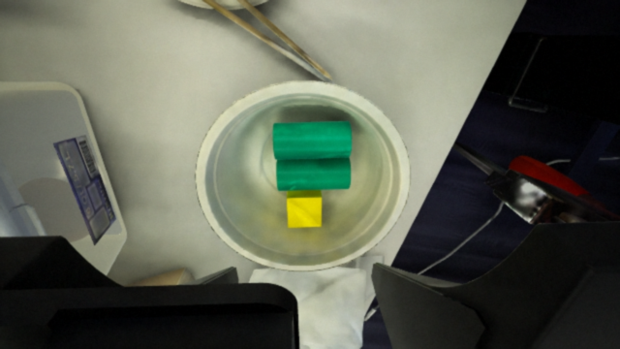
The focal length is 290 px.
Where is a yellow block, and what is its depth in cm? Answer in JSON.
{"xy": [298, 201], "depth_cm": 23.6}
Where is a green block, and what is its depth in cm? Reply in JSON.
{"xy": [308, 176], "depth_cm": 22.8}
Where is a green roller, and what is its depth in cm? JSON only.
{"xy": [317, 146], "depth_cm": 21.7}
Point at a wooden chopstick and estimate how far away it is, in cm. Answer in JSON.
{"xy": [281, 33], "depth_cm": 19.6}
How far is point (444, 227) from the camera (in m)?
1.233
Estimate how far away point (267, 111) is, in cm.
22.9
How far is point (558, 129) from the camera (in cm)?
105.3
